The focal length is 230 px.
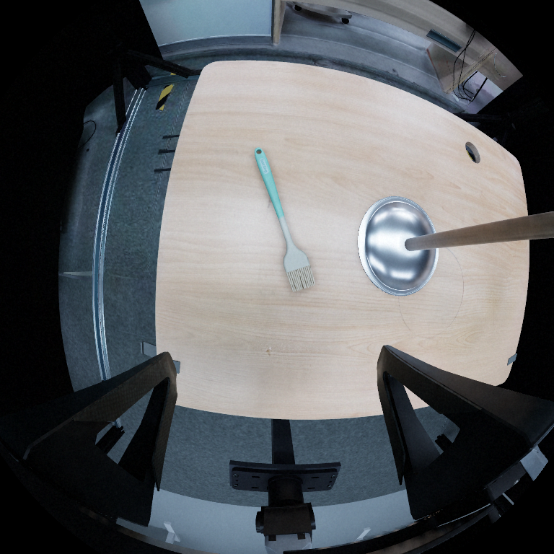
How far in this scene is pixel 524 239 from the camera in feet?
0.311

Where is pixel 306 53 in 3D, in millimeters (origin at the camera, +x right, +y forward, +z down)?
(165, 825, -1261)

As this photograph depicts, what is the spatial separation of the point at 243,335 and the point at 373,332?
183 mm

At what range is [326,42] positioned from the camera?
0.822 meters

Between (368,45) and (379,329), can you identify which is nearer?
(379,329)

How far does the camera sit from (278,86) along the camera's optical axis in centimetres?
27.4

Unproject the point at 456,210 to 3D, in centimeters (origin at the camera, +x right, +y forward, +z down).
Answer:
(31.1, 29.4, -11.5)

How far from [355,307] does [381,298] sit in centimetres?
4.2

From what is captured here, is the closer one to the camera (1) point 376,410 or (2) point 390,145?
(2) point 390,145

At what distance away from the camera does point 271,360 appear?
0.971ft

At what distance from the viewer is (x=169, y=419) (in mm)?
77

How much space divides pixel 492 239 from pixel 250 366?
31.7 cm

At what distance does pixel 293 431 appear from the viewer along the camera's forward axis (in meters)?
0.949

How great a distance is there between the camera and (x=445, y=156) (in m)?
0.289

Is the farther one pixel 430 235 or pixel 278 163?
pixel 278 163

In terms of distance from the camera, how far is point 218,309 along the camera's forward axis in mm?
290

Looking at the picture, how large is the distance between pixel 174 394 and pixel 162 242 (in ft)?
0.810
